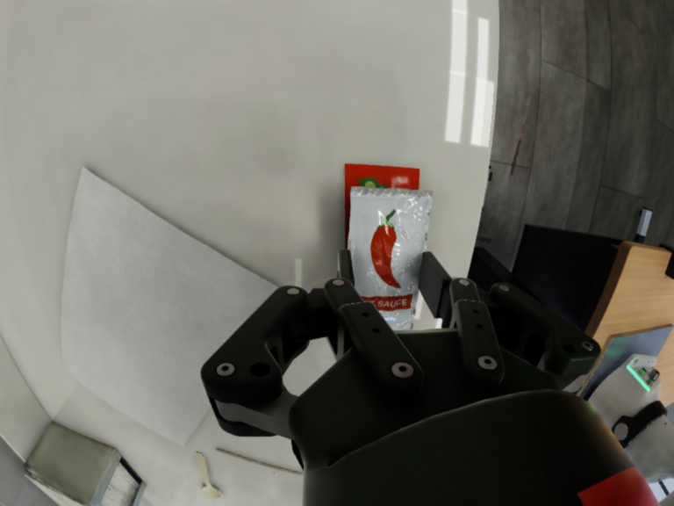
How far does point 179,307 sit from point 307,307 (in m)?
0.147

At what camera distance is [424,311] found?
0.222m

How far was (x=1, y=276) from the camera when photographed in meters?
0.205

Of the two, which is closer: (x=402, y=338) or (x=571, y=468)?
(x=571, y=468)

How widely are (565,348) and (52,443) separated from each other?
0.653m

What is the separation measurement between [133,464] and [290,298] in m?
0.514

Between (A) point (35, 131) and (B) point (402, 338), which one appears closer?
(B) point (402, 338)

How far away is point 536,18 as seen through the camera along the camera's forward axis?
2.620 feet

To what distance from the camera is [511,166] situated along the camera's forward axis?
1.054m

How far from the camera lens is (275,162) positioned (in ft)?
0.584

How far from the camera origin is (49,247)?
0.194 m

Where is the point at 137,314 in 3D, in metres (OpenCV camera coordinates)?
(-0.169, 0.052, 0.218)

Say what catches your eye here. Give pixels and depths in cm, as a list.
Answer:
- napkin holder (64,451): 27.7 cm
- white napkin (117,329): 22.5 cm

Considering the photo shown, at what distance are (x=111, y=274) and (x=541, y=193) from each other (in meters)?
1.413

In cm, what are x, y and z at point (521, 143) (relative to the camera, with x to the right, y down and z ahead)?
(73.7, -43.6, 101.6)

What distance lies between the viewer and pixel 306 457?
5.9 cm

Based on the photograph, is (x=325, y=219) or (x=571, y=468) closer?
(x=571, y=468)

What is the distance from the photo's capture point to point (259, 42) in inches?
5.84
